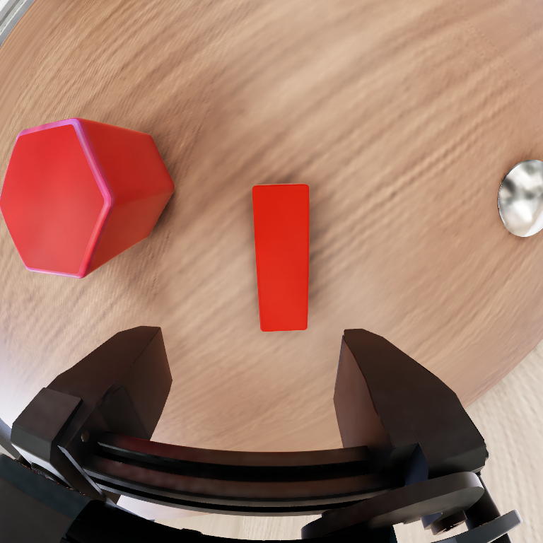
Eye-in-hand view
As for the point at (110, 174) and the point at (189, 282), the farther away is the point at (189, 282).
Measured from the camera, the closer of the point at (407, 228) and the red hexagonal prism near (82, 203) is the red hexagonal prism near (82, 203).
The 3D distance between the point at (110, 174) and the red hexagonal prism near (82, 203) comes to 8mm.
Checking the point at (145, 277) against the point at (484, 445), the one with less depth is the point at (484, 445).
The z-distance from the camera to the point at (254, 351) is 106mm.
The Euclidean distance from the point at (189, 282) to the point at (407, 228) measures 82mm.
